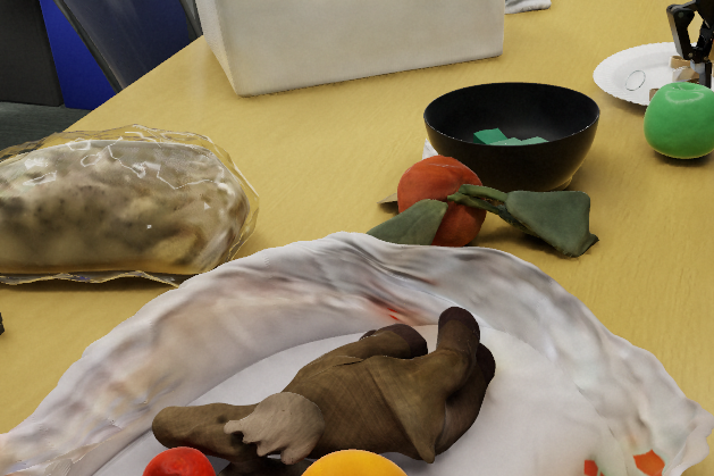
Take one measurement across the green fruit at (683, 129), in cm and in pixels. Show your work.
Real size ~ 7.9 cm
Endpoints: (683, 81), (683, 158)
Apparent size = 158 - 81 = 77 px
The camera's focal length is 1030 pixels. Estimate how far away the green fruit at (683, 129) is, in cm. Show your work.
Depth = focal length * real size / apparent size = 1030 * 7.9 / 77 = 105.7 cm
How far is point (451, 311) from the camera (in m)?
0.693
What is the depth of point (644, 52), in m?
1.287
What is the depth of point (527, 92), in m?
1.066
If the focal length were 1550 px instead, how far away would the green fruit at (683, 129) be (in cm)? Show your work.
Depth = focal length * real size / apparent size = 1550 * 7.9 / 77 = 159.0 cm
